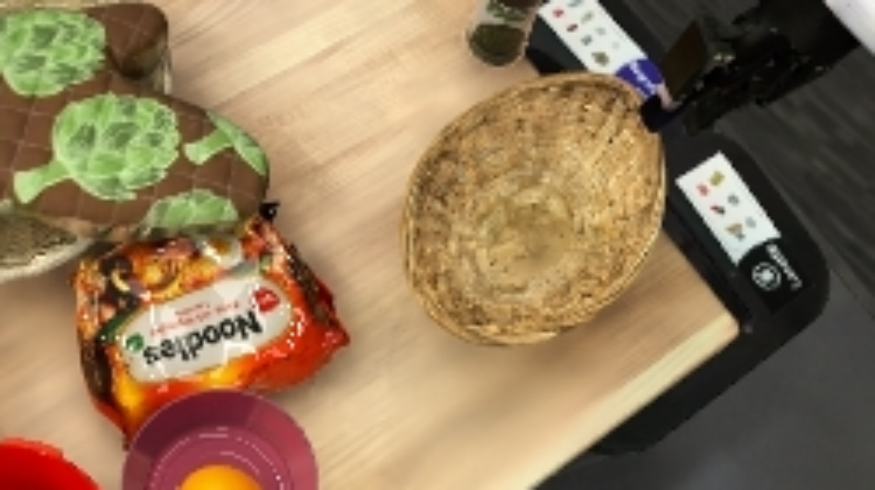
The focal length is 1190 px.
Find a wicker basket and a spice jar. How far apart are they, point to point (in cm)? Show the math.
Wicker basket: at (519, 211), depth: about 88.5 cm
Spice jar: at (502, 36), depth: about 88.9 cm
Offset across the image: about 13.2 cm
Depth offset = 88.9 - 88.5 = 0.4 cm
Total distance = sqrt(offset across the image^2 + depth offset^2) = sqrt(13.2^2 + 0.4^2) = 13.2 cm
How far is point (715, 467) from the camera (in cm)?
192.6
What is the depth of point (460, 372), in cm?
83.9
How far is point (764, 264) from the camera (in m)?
1.445
